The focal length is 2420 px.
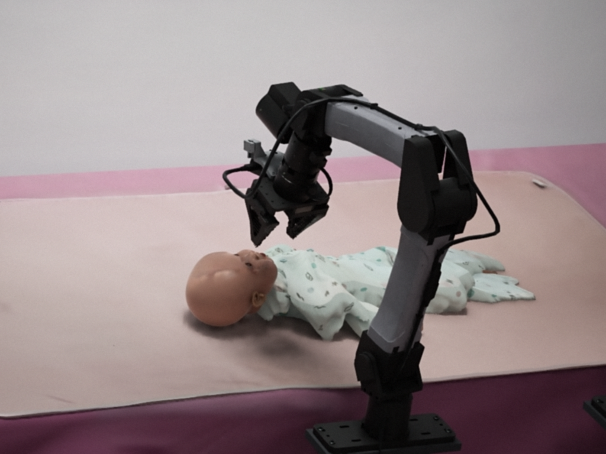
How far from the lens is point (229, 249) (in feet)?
12.911

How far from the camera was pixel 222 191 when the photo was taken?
414.7 cm

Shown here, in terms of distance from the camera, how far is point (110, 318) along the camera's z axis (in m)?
3.646

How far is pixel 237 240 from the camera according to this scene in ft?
13.028

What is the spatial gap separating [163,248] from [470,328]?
1.695 ft

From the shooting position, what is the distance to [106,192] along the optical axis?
4.086 m

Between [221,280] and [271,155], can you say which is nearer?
[271,155]

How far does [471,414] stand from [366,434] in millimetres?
305

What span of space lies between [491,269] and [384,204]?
0.289 metres

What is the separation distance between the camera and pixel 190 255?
389.2cm

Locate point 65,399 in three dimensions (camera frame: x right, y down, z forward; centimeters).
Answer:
(-33.3, 24.3, 339.6)

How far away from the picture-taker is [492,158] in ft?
14.650

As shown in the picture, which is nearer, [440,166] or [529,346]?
[440,166]

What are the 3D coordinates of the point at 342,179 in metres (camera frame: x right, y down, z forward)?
(0.071, -0.084, 4.278)

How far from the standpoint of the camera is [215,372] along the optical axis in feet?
11.588

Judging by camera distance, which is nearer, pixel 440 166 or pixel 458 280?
pixel 440 166

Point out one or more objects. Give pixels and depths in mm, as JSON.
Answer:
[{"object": "baby doll", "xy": [230, 281], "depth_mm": 3597}]

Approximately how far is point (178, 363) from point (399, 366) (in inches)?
14.29
